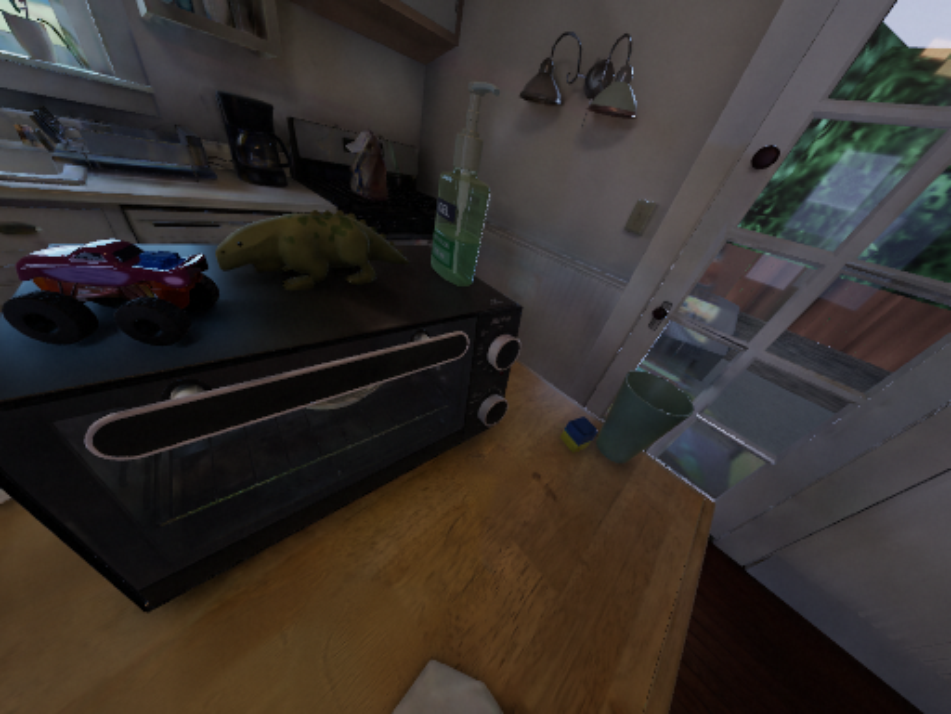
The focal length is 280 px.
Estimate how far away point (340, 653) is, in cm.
21.8
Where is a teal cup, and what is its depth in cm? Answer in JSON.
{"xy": [641, 395], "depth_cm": 42.9}
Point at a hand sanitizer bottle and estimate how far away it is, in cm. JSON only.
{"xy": [459, 207], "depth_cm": 27.7}
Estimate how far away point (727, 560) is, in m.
1.286
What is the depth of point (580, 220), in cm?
136.9
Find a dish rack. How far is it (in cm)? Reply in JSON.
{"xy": [95, 149], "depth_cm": 93.4}
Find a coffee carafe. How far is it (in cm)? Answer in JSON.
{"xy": [264, 153], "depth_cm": 126.2}
